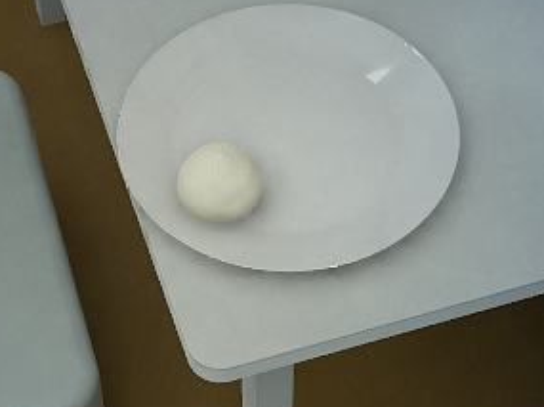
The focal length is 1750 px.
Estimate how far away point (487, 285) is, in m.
1.544
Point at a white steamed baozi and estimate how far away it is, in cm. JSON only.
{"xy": [214, 186], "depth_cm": 155.7}
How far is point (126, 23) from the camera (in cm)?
173.9
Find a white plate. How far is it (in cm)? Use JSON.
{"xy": [344, 148], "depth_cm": 162.9}
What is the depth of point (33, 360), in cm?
210.1
